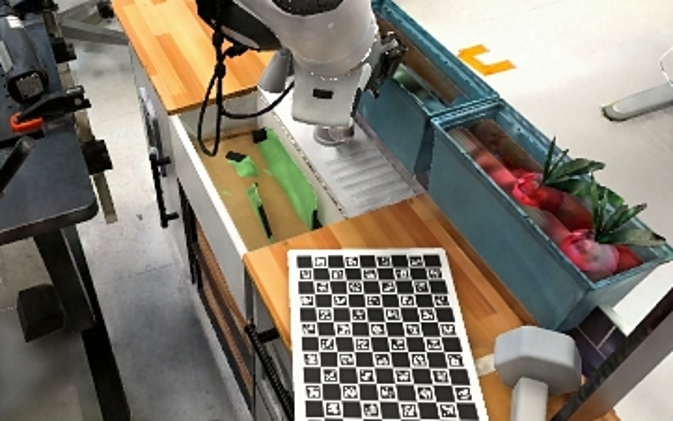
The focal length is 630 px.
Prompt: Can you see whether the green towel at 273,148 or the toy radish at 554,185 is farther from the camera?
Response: the green towel

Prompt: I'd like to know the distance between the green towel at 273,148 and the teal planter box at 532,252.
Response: 496 mm

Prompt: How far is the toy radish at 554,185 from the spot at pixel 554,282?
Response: 99 mm

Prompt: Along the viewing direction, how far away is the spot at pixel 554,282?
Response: 699 mm

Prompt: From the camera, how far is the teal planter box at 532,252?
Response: 714 mm

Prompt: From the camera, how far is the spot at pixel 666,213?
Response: 1787 mm

